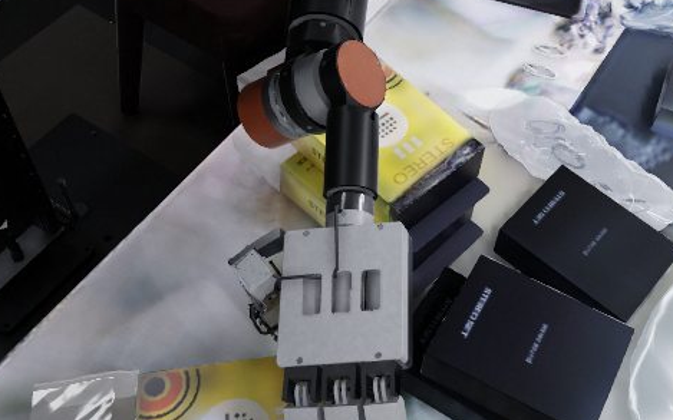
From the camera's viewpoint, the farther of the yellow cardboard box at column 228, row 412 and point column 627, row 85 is point column 627, row 85.
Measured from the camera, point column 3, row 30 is 27 inches away.
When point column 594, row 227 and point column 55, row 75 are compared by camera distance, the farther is point column 55, row 75.
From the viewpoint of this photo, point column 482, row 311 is 34 inches away.
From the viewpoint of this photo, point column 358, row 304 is 28 inches away.
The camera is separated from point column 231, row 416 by 32 inches.
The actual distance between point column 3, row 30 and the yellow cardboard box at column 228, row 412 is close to 14 inches.
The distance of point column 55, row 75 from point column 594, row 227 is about 58 inches.
